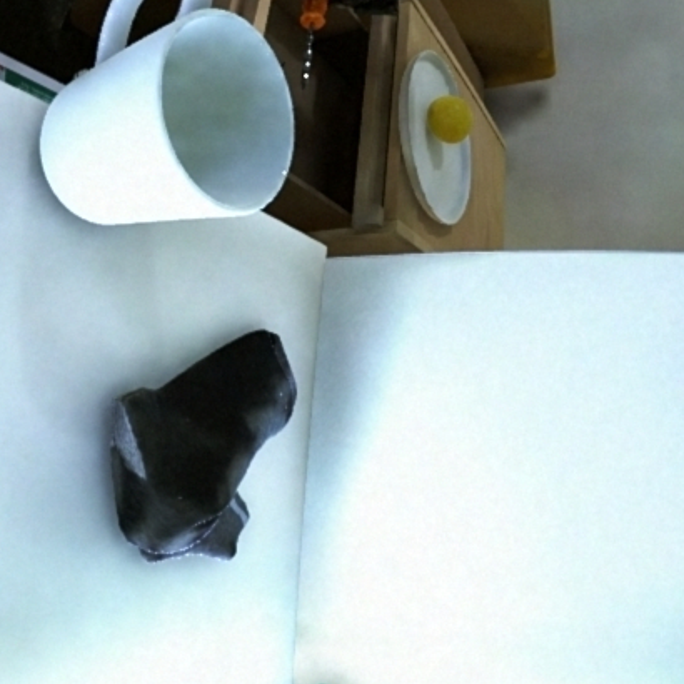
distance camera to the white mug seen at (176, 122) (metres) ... 0.30
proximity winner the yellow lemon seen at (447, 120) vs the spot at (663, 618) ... spot at (663, 618)
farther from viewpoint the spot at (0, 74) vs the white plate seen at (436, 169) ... white plate seen at (436, 169)
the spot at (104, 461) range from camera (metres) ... 0.30
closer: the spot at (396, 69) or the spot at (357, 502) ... spot at (357, 502)
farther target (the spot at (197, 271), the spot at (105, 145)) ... spot at (197, 271)
